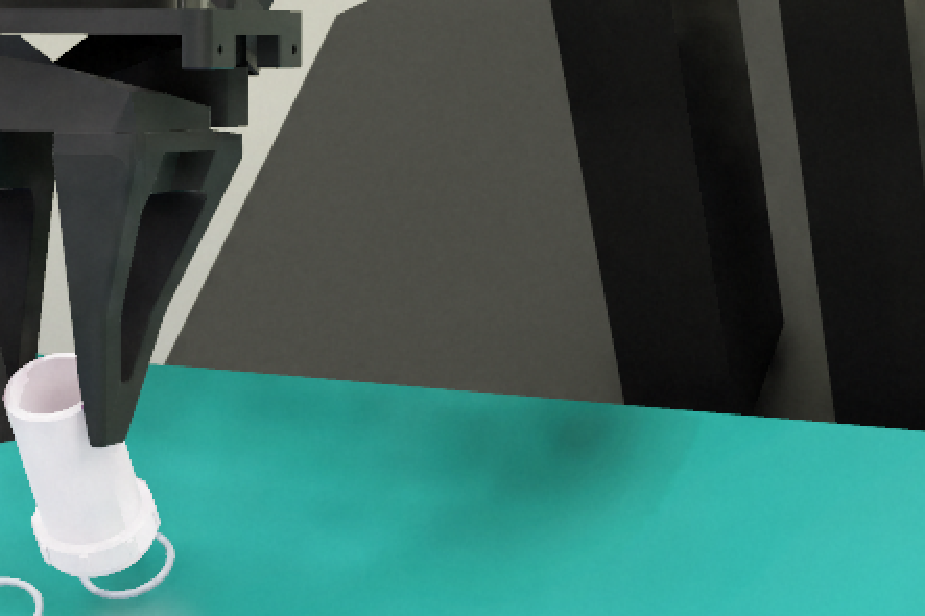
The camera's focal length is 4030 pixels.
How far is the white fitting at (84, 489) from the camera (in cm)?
97.6
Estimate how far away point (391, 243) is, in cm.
188.8
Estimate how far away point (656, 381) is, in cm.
173.5
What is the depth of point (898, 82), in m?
1.576
